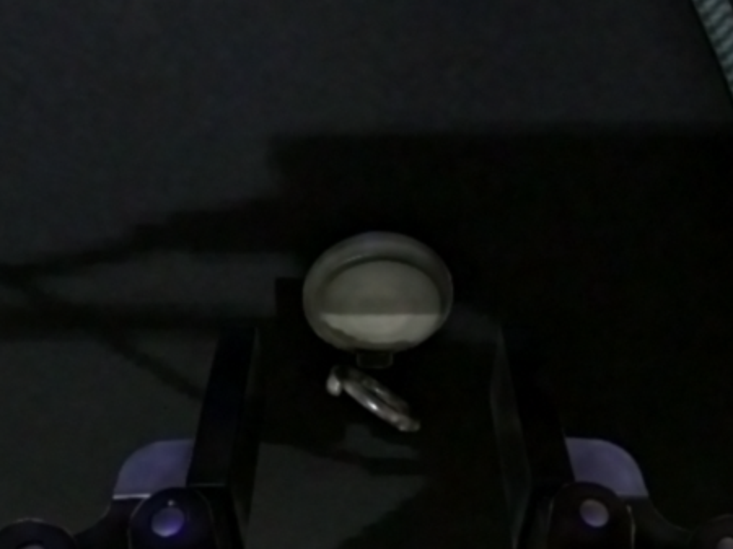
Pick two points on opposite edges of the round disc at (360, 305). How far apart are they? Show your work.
Physical size ≈ 3.3 cm
Edges: (319, 335), (435, 252)
Size in pixels = √((435 - 319)² + (335 - 252)²) = 143 px
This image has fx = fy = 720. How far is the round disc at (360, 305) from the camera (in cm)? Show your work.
Distance = focal length × physical size / size in pixels = 720 × 3.3 / 143 = 16.6 cm
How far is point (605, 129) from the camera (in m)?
0.141
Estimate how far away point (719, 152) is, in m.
0.145
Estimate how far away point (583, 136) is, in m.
0.142
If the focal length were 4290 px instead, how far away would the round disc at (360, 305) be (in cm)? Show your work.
Distance = focal length × physical size / size in pixels = 4290 × 3.3 / 143 = 99.0 cm
